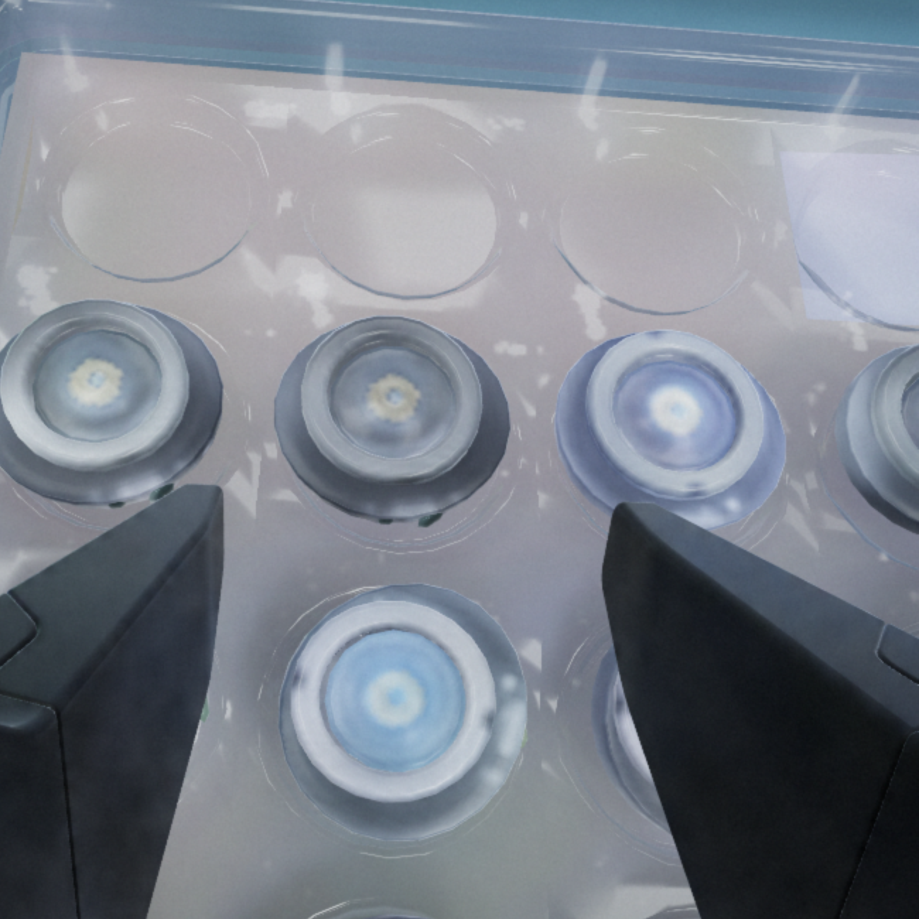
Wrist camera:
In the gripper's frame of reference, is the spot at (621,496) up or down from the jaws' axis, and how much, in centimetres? 2.1 down
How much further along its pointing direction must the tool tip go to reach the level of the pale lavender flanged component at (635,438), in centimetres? 5.7
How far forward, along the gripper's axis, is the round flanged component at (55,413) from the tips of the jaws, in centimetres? 5.7
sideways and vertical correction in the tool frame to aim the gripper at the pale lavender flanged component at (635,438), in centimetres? 4.0 right, 1.3 down
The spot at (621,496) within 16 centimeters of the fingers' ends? Yes
